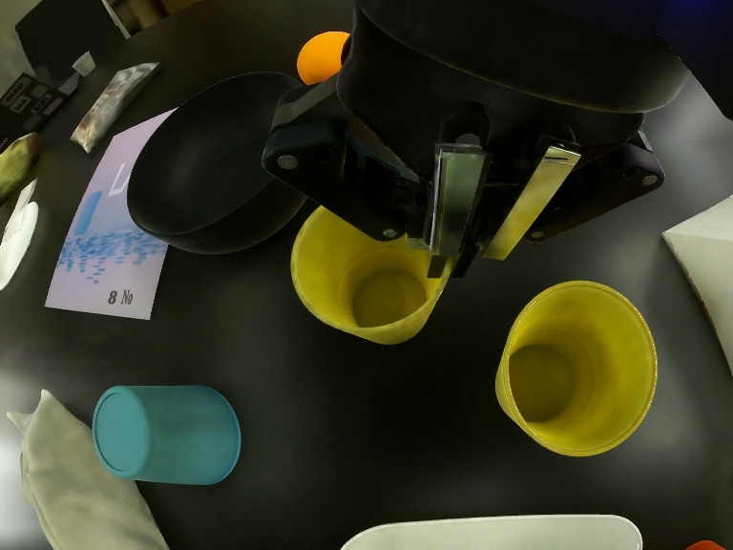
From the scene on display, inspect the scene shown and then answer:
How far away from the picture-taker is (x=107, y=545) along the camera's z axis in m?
0.138

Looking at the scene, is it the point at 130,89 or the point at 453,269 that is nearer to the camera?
the point at 453,269

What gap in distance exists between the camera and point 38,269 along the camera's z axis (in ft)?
1.128

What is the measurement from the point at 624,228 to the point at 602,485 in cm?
19.4

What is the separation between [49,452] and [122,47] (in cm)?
99.5

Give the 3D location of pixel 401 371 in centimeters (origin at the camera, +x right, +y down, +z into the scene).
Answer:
(2.3, 6.3, 21.9)

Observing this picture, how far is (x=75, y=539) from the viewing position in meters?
0.128

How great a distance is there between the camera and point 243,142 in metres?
0.299

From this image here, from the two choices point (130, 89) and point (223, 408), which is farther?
point (130, 89)

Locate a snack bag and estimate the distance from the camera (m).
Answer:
[118, 94], 0.437 m

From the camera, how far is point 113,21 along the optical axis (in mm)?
873

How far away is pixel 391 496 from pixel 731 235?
0.294 m

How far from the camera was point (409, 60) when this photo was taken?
61 millimetres

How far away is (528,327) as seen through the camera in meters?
0.169

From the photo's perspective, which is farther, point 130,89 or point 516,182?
point 130,89

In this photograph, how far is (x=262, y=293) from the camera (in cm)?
25.9

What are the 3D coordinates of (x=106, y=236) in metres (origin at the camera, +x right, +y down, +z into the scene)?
(-0.302, -0.045, 0.324)

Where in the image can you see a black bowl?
(236,239)

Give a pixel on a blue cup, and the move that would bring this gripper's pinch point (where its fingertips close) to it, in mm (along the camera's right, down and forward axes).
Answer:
(157, 438), offset (-151, 95, -23)

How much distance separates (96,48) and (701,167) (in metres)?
1.805
